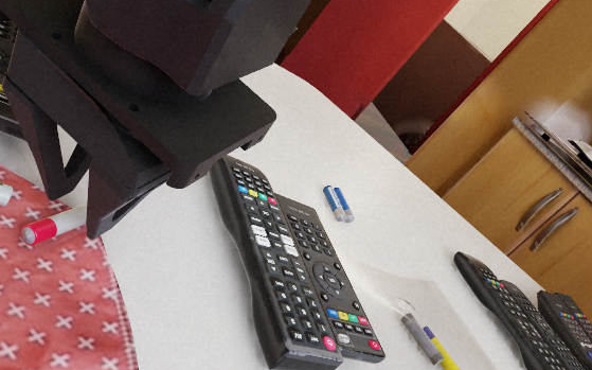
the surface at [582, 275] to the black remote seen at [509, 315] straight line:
127.3 centimetres
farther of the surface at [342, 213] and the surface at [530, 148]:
The surface at [530, 148]
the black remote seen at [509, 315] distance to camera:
58.8 centimetres
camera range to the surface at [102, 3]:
18.1 centimetres
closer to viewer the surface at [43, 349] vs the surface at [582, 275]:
The surface at [43, 349]
